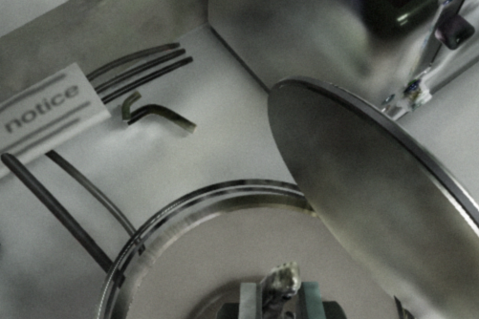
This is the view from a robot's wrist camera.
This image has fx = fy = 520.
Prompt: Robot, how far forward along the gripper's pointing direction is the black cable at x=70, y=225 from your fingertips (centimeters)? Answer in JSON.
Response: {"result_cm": 16.8}

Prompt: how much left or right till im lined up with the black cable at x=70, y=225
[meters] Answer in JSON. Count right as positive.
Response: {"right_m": -0.130}

